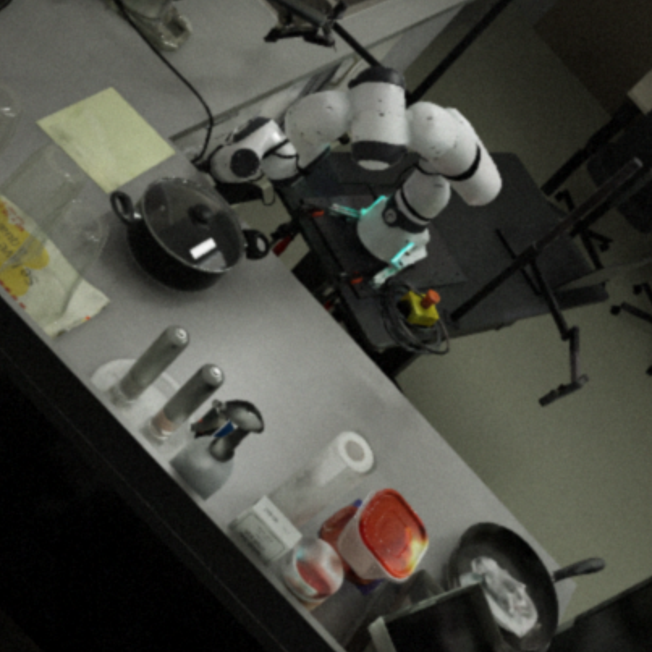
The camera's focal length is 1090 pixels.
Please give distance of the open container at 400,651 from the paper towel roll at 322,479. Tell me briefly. It comes to 0.34 meters.
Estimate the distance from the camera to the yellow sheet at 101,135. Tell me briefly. The camera is 2.49 meters from the yellow sheet at 101,135.
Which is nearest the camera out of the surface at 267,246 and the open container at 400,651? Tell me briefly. Closer: the open container at 400,651
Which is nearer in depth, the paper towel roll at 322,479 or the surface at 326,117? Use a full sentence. The paper towel roll at 322,479 is closer to the camera.
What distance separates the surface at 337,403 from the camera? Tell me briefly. About 2.46 meters.
